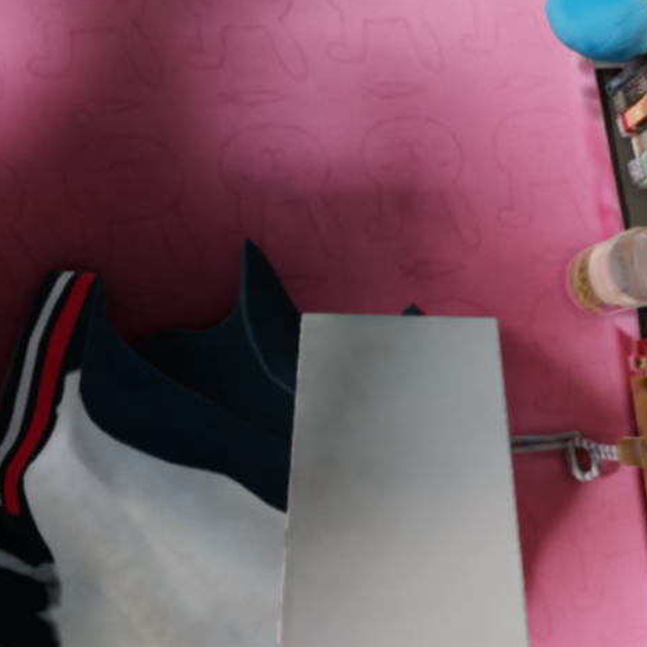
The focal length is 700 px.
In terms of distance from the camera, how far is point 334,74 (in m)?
0.50

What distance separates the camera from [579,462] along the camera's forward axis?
0.49 metres

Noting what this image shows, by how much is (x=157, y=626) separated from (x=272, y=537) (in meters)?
0.07

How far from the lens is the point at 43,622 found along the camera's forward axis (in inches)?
15.37

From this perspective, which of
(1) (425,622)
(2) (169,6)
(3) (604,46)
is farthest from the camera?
(2) (169,6)

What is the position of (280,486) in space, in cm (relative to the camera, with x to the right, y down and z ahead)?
(-2.1, 8.1, 35.1)

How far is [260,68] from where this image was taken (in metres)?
0.49

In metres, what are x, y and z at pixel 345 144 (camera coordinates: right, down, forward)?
(0.016, -0.127, 0.495)

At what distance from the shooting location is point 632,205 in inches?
20.95

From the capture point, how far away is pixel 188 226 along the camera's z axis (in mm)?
475

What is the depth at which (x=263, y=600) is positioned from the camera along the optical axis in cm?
35.9

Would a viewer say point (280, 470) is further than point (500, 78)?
No

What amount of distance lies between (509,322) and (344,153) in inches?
6.60

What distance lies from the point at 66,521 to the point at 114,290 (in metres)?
0.16

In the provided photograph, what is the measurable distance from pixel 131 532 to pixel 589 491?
1.029ft

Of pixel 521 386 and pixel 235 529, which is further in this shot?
pixel 521 386

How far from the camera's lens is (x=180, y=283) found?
47.0 centimetres
